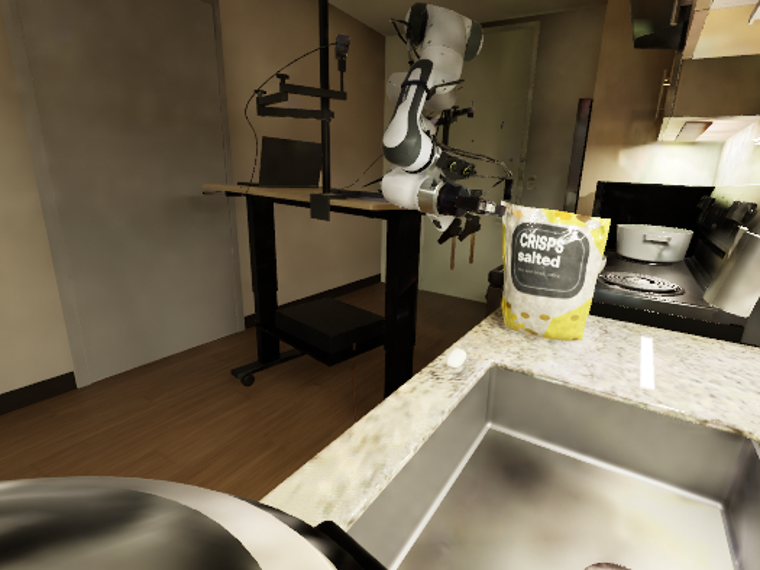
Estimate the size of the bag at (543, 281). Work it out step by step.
Actual size: about 26.1 cm
Edges: (535, 335), (555, 211)
Apparent size = sqrt((555 - 535)^2 + (335 - 211)^2) = 126 px
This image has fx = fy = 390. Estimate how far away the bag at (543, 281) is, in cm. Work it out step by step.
Depth = focal length * actual size / apparent size = 390 * 26.1 / 126 = 80.8 cm
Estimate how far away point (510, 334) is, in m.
0.839
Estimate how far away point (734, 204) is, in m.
0.924
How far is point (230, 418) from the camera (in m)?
1.853
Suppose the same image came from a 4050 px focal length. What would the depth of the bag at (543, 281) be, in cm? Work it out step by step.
Depth = focal length * actual size / apparent size = 4050 * 26.1 / 126 = 838.9 cm
